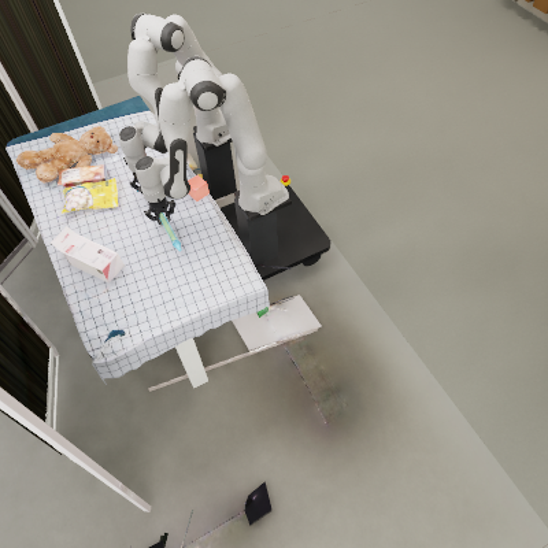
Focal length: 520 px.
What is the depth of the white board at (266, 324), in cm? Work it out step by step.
Physical span ≈ 39.8 cm
Endpoints: (239, 334), (310, 310)
Apparent span = √((310 − 239)² + (334 − 310)²) = 75 px
Distance = focal length × physical span ÷ apparent span = 520 × 39.8 ÷ 75 = 275.9 cm
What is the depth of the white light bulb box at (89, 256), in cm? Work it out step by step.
Physical span ≈ 29.4 cm
Endpoints: (54, 238), (118, 272)
Apparent span = √((118 − 54)² + (272 − 238)²) = 72 px
Distance = focal length × physical span ÷ apparent span = 520 × 29.4 ÷ 72 = 212.3 cm
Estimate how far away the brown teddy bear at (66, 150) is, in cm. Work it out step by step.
Physical span ≈ 41.1 cm
Endpoints: (24, 168), (108, 134)
Apparent span = √((108 − 24)² + (168 − 134)²) = 91 px
Distance = focal length × physical span ÷ apparent span = 520 × 41.1 ÷ 91 = 234.9 cm
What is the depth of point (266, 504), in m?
2.216
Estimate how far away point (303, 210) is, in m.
3.013
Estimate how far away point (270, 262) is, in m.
2.805
